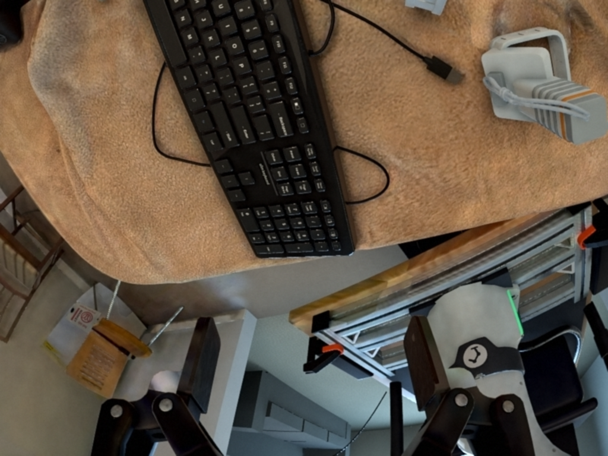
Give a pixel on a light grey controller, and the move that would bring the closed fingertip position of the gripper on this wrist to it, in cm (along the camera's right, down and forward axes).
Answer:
[515,88], offset (16.7, -15.1, 4.5)

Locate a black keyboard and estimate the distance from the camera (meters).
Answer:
(214,56), 0.224 meters

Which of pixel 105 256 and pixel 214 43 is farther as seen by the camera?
pixel 105 256

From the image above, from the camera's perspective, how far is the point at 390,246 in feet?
4.67

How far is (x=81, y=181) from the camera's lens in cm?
35.0

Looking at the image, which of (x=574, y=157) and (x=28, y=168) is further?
(x=28, y=168)

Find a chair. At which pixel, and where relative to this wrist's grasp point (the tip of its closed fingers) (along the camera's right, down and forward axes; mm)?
(28,264), offset (-1630, 177, 1104)

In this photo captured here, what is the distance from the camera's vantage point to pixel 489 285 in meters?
0.38

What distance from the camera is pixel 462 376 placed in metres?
0.09

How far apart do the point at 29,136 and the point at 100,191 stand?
0.563 feet

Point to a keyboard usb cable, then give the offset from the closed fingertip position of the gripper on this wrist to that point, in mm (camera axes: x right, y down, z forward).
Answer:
[441, 67], offset (115, -177, 79)

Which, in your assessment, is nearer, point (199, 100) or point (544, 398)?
point (199, 100)

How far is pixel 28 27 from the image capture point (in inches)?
7.79

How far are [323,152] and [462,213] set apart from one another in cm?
18.2

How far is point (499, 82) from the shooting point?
0.19m

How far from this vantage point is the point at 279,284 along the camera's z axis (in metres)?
1.71

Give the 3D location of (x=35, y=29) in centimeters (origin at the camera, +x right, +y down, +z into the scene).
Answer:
(-27.5, -20.3, 17.1)

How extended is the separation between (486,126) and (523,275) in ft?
0.91

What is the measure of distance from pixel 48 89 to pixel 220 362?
1.76 metres

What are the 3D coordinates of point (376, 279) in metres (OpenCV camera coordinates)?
(0.122, 0.087, 0.492)

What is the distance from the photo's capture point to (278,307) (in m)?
1.86
